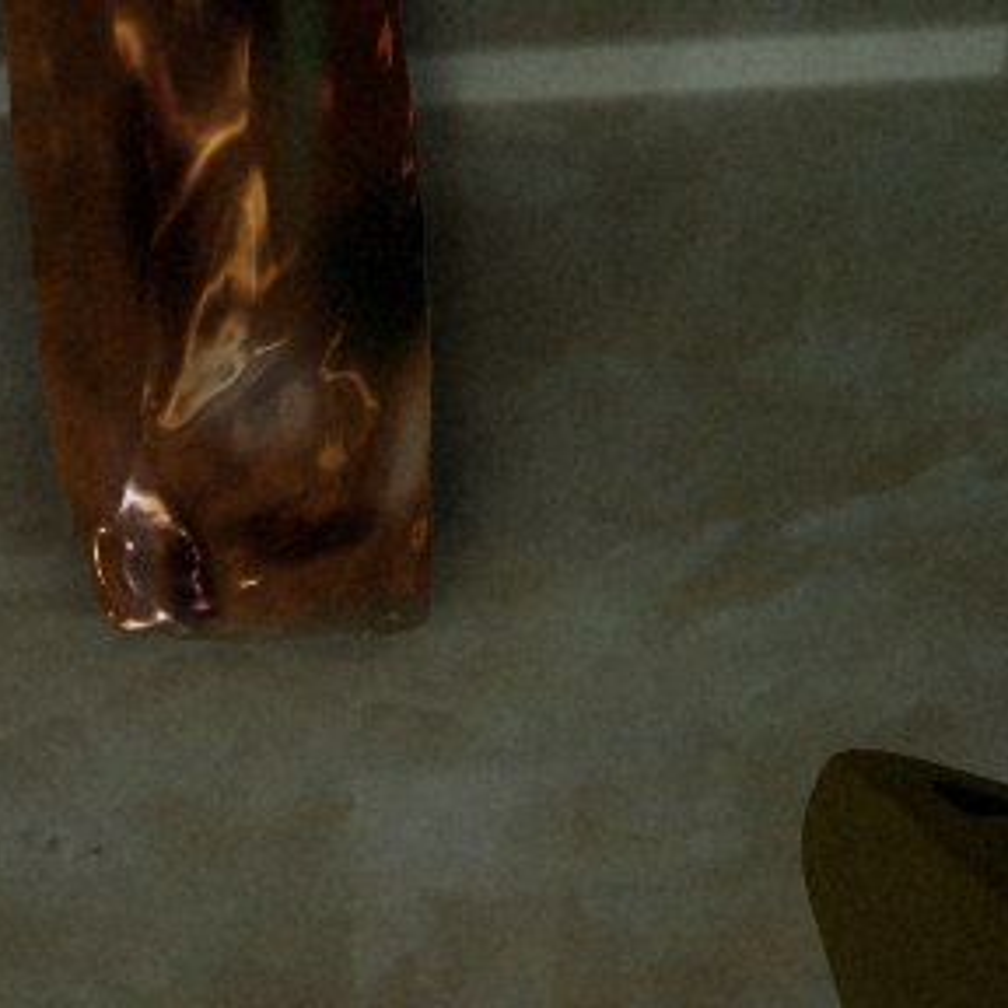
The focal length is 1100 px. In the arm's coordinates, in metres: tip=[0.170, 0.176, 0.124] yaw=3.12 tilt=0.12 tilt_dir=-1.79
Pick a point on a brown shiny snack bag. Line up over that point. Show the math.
Brown shiny snack bag: pixel (250, 169)
Where the gripper would land: (334, 504)
Offset right in the picture ~ -0.010 m
Offset up in the picture ~ 0.045 m
Picture right, in the arm's axes = (cos(yaw), sin(yaw)) = (cos(3.12), sin(3.12)) = (-1.000, 0.022)
Picture up, in the arm's axes = (-sin(yaw), cos(yaw)) = (-0.022, -1.000)
Move = offset right * picture right + offset up * picture up = -0.010 * (-1.000, 0.022) + 0.045 * (-0.022, -1.000) = (0.009, -0.045) m
Target = tip + move = (0.170, 0.176) + (0.009, -0.045) = (0.179, 0.131) m
Distance to move = sqrt(0.009**2 + (-0.045)**2) = 0.046 m
Lined up to begin with (within 0.02 m)? 0.046 >= 0.02, so no
